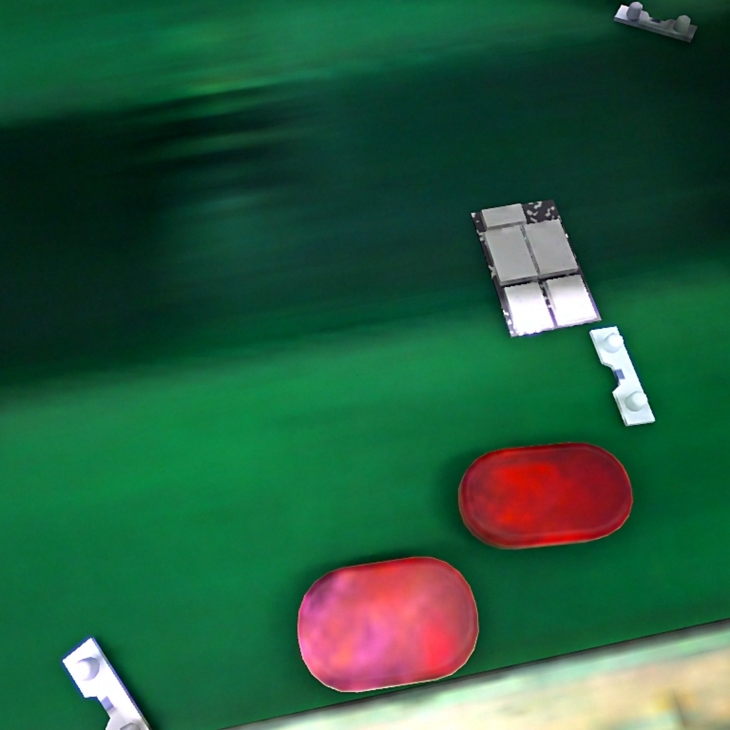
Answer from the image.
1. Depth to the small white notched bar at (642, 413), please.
Estimated at 8.7 in.
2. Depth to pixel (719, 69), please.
Estimated at 11.7 in.
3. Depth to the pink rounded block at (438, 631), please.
Estimated at 7.2 in.
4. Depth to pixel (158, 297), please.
Estimated at 9.9 in.
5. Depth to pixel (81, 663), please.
Estimated at 7.3 in.
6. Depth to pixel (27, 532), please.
Estimated at 8.3 in.
